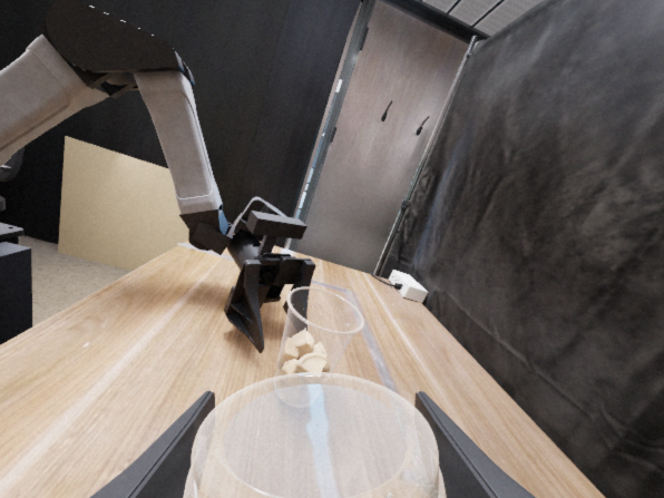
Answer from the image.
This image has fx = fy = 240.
distance from fingertips to the clear container seen at (335, 320): 24.6 centimetres
